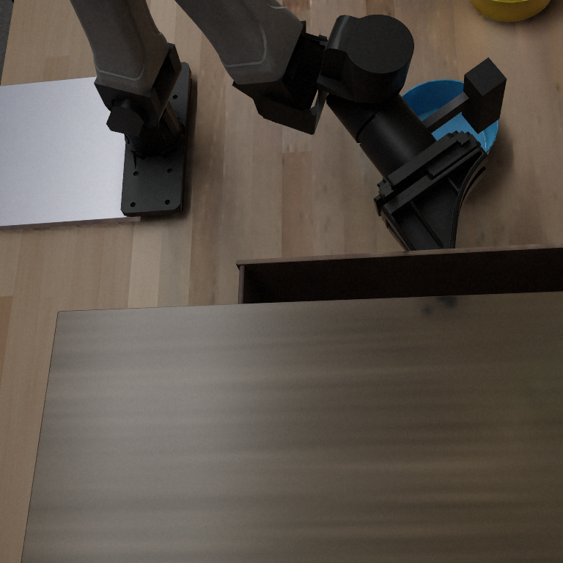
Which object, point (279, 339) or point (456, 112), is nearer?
point (279, 339)

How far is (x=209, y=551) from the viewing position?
14.67 inches

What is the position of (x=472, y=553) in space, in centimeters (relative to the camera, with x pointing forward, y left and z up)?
(35.3, -7.7, -10.9)

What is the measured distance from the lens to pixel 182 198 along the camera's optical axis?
996 mm

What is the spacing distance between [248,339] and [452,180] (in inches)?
16.00

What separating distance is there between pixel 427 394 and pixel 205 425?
0.328 feet

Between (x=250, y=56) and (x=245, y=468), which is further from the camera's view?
(x=250, y=56)

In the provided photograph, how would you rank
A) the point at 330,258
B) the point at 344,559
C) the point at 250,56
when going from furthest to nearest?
the point at 250,56 → the point at 330,258 → the point at 344,559

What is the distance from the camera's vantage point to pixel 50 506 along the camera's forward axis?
15.50 inches

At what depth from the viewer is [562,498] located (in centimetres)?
35.5

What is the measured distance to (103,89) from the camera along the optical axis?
883 mm

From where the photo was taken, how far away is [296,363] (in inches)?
15.73

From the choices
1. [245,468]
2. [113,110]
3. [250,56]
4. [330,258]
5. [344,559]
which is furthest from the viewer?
[113,110]

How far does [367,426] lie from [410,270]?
1.049 feet

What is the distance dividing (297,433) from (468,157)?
16.82 inches

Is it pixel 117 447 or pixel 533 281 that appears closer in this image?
pixel 117 447

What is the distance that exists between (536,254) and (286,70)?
0.912 ft

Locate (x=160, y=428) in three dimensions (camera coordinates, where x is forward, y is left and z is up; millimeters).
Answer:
(399, 55, -67)

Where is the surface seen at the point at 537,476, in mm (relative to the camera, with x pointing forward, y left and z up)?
(360, -105, -80)

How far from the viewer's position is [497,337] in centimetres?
38.7

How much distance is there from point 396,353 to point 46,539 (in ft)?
0.576

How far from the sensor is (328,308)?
1.337ft

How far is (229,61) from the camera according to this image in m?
0.765
